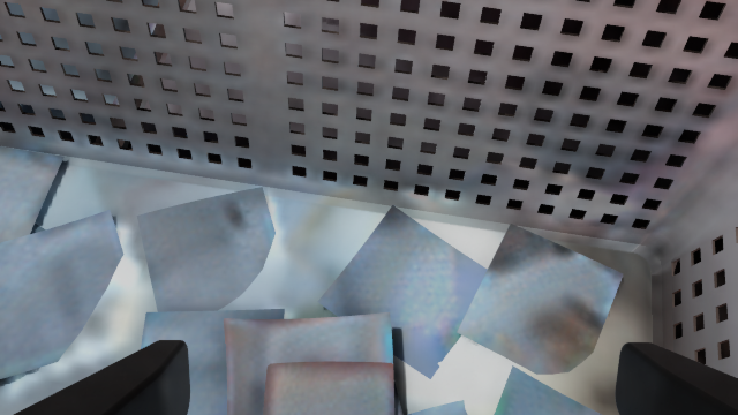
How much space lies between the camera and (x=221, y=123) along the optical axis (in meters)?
0.267

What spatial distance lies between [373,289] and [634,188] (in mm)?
102

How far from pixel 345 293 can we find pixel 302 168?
5.9cm

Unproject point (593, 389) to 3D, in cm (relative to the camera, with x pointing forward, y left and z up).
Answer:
(25.7, -8.0, -6.5)

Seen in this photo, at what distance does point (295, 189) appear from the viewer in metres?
0.289

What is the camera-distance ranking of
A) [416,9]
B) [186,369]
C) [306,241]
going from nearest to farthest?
[186,369] < [306,241] < [416,9]

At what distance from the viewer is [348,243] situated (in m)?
0.280

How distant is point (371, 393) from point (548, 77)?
12.0cm

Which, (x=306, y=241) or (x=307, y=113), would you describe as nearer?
(x=307, y=113)

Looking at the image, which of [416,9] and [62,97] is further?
[416,9]

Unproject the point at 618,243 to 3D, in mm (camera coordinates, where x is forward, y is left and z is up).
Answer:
(282, -98, -14)

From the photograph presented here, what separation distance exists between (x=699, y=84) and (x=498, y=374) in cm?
11.8

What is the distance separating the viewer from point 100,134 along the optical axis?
282mm

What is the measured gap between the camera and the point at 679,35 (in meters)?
0.209

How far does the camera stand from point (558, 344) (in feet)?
0.861

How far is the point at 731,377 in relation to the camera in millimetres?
92

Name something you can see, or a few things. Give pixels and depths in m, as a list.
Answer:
- white basket [295,280]: 0.273 m
- flat blue-grey square [405,273]: 0.272 m

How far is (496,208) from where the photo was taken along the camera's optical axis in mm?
281
